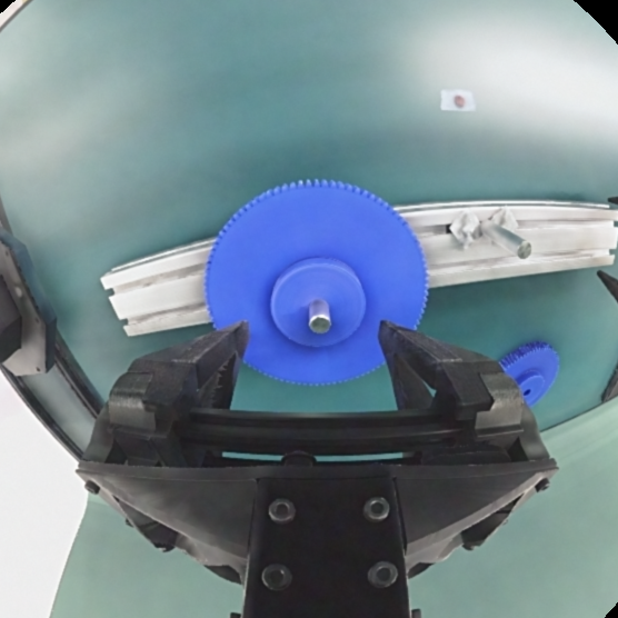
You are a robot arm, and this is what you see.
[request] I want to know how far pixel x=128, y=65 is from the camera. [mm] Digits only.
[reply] 143
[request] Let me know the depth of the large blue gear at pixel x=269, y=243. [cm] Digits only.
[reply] 17.3
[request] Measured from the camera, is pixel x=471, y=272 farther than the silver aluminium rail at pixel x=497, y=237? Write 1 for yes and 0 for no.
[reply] 1
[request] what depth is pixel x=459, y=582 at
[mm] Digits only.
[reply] 218
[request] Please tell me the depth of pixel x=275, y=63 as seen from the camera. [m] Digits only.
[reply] 0.157
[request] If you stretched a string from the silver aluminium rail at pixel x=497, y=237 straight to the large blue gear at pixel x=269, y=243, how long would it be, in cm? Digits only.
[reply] 14.9
